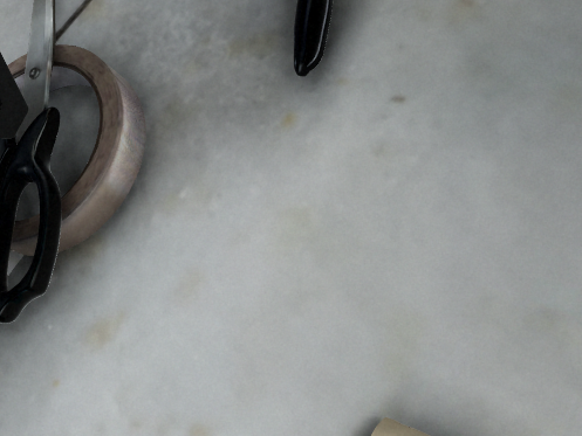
What is the distance between the camera and the black-handled scissors @ <20, 154>? Round it. Say it as you would aloud. Answer: thirty-three centimetres
Give the 3D distance separating the spot at <450, 1> and the spot at <472, 186>. Round it. Say it as you would aloud. Answer: eight centimetres
Would you say the spot at <450, 1> is behind the spot at <545, 351>, depth-wise, from the camera's view? (Y/N) Answer: Y
Please give distance of the beige tape roll @ <103, 168> from the spot at <239, 9>. Round it. Say it as you would aloud. Answer: ten centimetres
Tell me how far into the scene the beige tape roll @ <103, 168> sits, measured from the camera. Round it. Say it as you would aloud. Answer: thirty-two centimetres
Where along the depth axis is the spot at <239, 9>, counting from the camera? Round it. Say it as you would aloud. Answer: thirty-five centimetres
